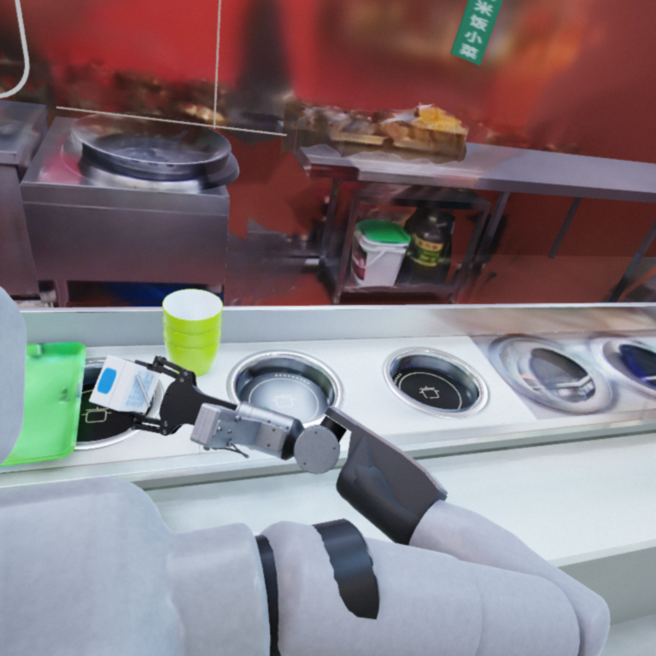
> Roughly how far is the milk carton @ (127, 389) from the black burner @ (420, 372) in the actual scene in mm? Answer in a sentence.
They're about 722mm apart.
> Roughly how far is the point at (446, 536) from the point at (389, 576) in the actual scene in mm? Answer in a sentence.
They're about 190mm apart.
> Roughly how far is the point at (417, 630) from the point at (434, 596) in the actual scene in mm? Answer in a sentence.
They're about 27mm apart.
